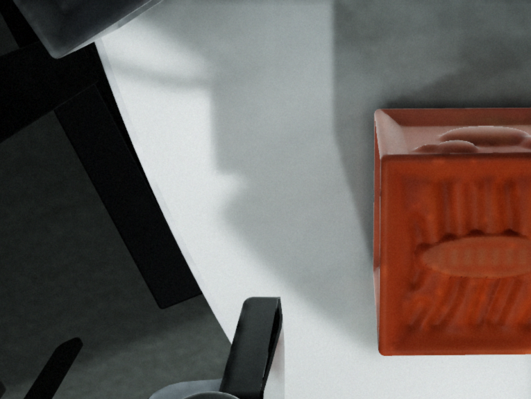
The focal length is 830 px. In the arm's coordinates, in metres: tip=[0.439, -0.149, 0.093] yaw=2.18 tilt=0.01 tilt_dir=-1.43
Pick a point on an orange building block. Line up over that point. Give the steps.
Orange building block: at (468, 276)
Spot straight below the gripper: (470, 241)
Error right in the image ≈ 0.000 m
Error up in the image ≈ -0.009 m
Image right, in the arm's axes = (cos(yaw), sin(yaw)) = (cos(2.18), sin(2.18)) = (-0.572, 0.820)
Image up, in the arm's axes = (-sin(yaw), cos(yaw)) = (-0.820, -0.572)
Move = error right * image right + error up * image up = 0.000 * (-0.572, 0.820) + (-0.009) * (-0.820, -0.572) = (0.007, 0.005) m
Target = tip + move = (0.439, -0.149) + (0.007, 0.005) = (0.446, -0.144) m
Length of the move = sqrt(0.007^2 + 0.005^2) = 0.009 m
Lined up before moving (within 0.02 m)? 0.009 < 0.02, so yes
